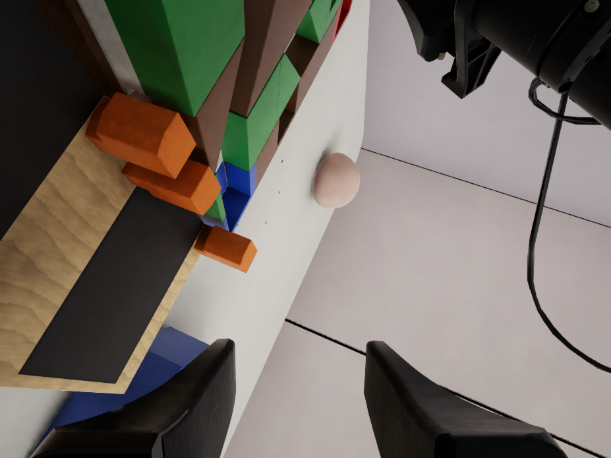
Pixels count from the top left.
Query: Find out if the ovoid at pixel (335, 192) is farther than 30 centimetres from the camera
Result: yes
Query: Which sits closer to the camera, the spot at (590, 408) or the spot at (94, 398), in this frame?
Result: the spot at (94, 398)
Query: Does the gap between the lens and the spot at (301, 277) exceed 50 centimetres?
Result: yes
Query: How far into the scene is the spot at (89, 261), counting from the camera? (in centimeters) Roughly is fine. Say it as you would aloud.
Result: thirteen centimetres
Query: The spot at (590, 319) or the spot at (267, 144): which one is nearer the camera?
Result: the spot at (267, 144)
